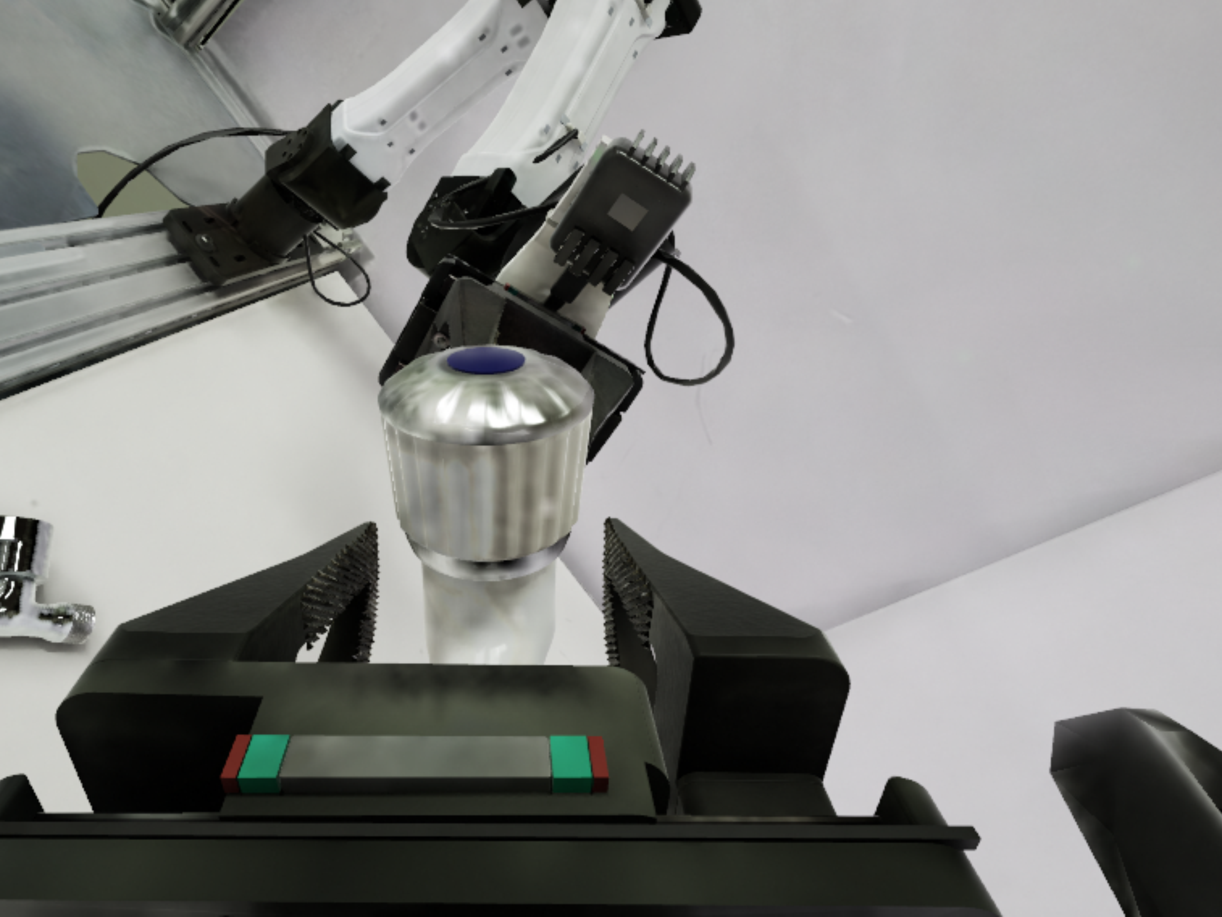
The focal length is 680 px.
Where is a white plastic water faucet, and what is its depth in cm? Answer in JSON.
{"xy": [499, 472], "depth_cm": 11.2}
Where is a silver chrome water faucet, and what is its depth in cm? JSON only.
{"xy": [7, 598], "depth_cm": 32.6}
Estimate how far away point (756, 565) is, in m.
0.897
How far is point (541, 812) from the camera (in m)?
0.067
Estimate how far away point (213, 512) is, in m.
0.481
